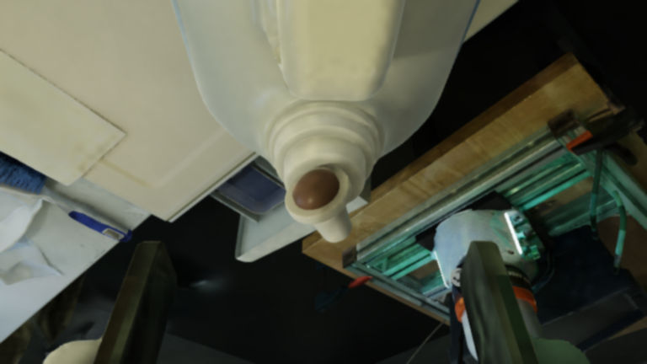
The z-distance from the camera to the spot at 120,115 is 46.4 cm.
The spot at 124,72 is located 36.5 cm from the end effector's fingertips.
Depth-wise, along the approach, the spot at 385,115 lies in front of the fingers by 9.4 cm.
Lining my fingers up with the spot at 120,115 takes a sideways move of 21.0 cm to the left.
